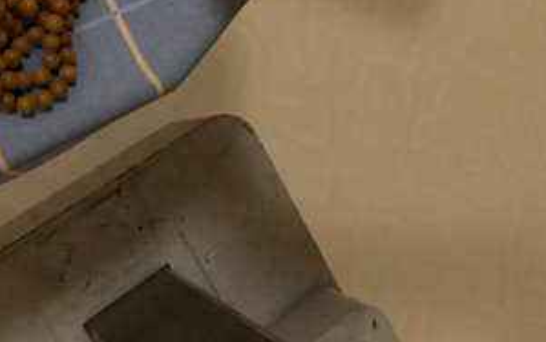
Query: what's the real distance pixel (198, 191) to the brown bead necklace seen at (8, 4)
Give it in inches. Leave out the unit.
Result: 19
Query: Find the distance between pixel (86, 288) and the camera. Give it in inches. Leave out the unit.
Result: 25
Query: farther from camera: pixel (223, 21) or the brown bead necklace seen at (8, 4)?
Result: pixel (223, 21)
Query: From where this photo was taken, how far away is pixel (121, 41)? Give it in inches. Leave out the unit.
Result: 11
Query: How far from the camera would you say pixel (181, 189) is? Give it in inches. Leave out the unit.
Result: 28
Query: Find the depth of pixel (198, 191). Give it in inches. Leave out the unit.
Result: 28
